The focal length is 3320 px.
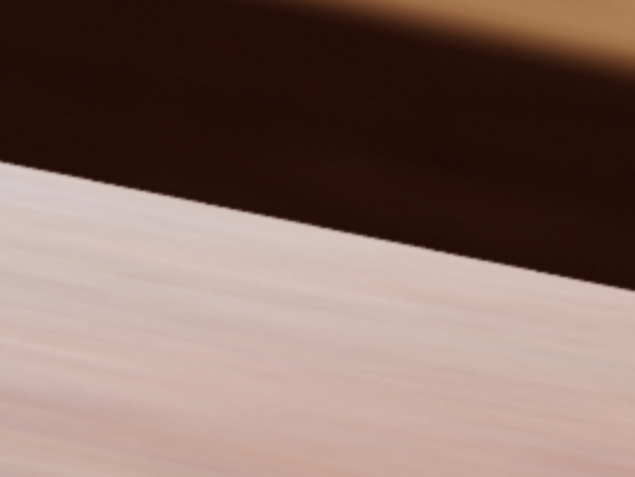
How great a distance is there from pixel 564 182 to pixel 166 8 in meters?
0.12

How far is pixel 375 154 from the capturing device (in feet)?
3.09

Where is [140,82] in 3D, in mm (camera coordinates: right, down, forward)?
(-50, -44, 934)

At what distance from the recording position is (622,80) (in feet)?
3.07

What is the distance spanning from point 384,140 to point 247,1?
57mm

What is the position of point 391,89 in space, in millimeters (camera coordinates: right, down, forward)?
(21, -42, 936)

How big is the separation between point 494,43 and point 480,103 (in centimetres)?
1.8

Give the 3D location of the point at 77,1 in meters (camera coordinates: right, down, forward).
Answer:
(-0.067, -0.066, 0.925)

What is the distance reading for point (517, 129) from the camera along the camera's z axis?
37.04 inches

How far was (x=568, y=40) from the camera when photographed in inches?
36.71

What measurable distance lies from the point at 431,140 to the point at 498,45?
0.03 m

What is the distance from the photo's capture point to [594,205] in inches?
37.37

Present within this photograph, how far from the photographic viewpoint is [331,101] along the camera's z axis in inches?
36.88

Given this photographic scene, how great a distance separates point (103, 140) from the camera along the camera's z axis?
0.94 meters

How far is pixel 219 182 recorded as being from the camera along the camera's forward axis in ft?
3.10

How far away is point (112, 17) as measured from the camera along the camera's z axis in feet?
3.04

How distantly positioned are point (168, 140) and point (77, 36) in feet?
0.13
